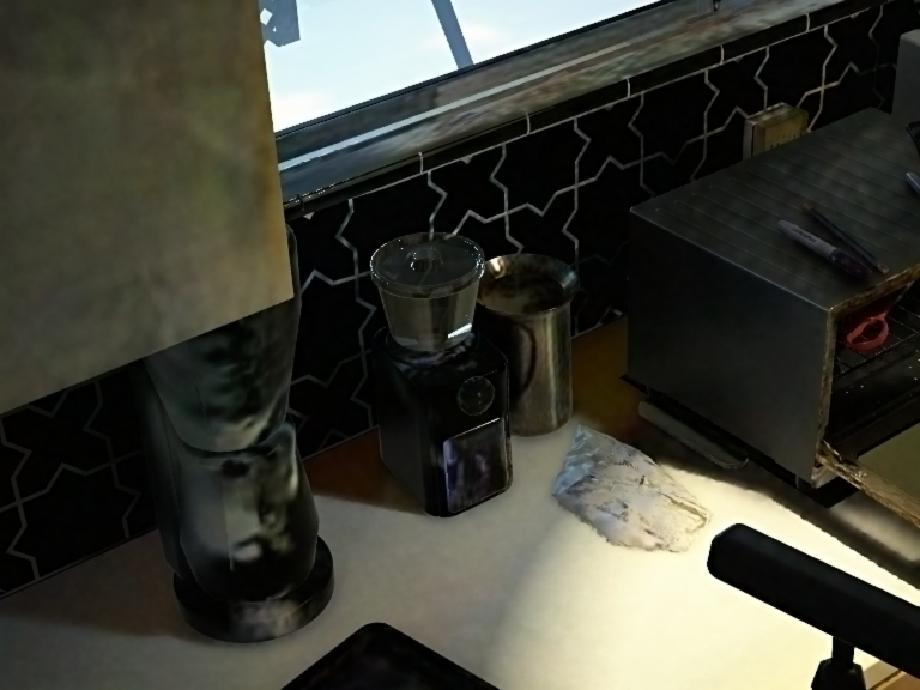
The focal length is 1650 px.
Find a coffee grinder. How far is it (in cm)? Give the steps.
Position in the image: (418, 282)
Endpoints: (428, 232), (453, 516)
Span in the image = √((453 - 428)² + (516 - 232)²) = 285 px
Actual span ≈ 31.4 cm
Distance = focal length × actual span / span in the image = 1650 × 31.4 / 285 = 181.8 cm
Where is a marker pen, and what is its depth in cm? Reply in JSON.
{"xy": [791, 230], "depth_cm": 179.3}
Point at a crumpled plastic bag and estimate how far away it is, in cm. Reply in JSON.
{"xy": [629, 496], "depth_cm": 182.4}
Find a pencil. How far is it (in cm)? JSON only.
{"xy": [859, 249], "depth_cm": 176.2}
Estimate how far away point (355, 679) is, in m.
1.62
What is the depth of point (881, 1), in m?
2.21
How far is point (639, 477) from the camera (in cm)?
185.4
